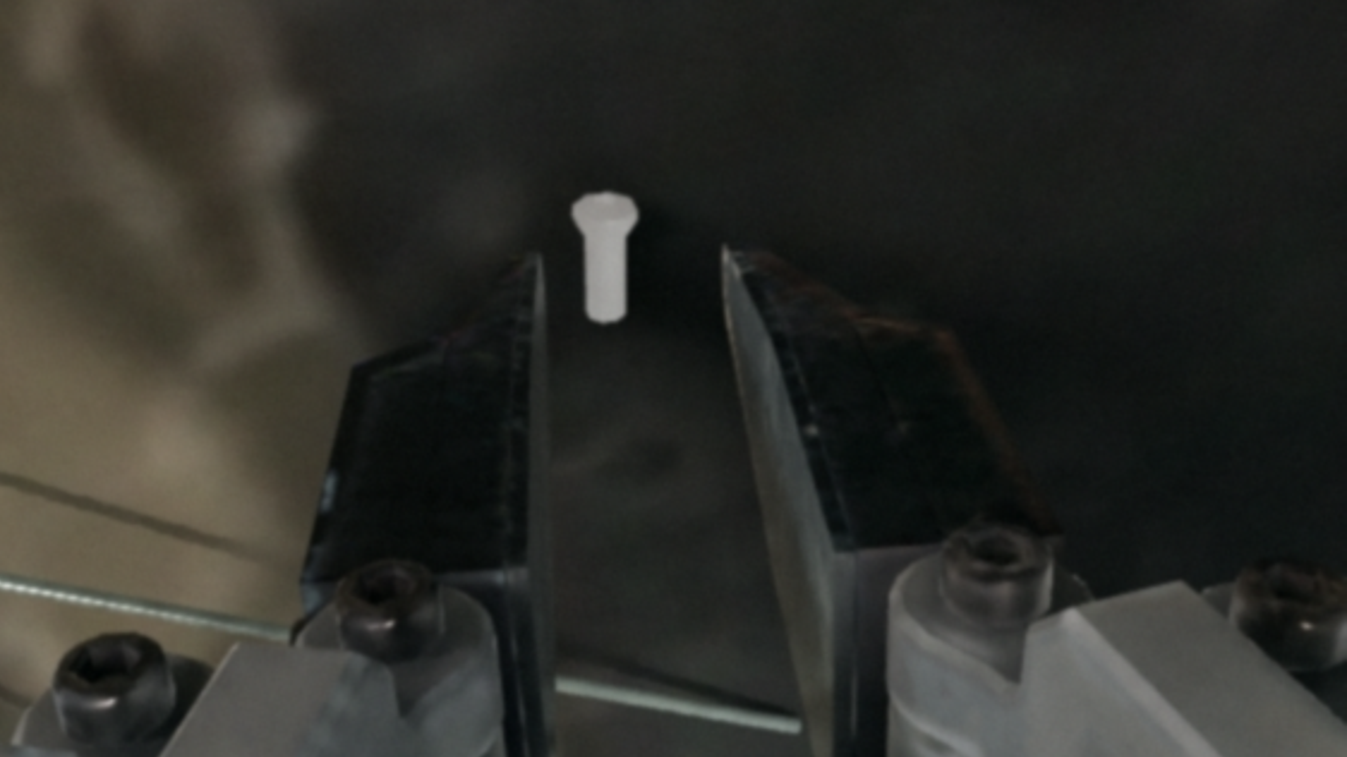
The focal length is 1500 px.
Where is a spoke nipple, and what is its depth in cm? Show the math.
Location: (605, 245)
Edges: (602, 194), (620, 316)
Apparent size = sqrt((620 - 602)^2 + (316 - 194)^2) = 123 px
Real size: about 1.2 cm
Depth = focal length * real size / apparent size = 1500 * 1.2 / 123 = 14.6 cm
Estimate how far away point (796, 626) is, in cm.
10.1
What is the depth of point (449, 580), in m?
0.08
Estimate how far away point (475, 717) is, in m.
0.07
